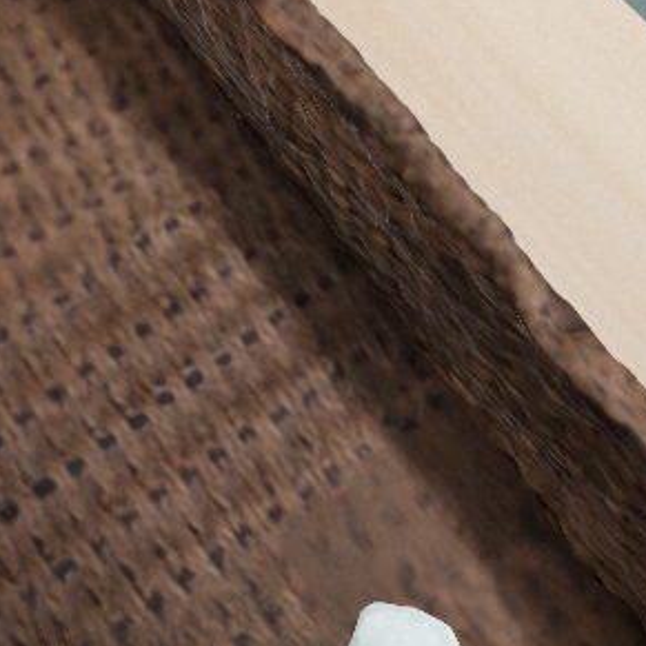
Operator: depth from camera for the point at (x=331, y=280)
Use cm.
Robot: 37.8
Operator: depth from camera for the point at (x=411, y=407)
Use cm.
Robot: 35.9
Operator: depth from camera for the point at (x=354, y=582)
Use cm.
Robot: 34.0
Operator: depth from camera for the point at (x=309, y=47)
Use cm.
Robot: 27.5
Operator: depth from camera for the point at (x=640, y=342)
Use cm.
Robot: 37.2
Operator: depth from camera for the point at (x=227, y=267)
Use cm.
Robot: 38.1
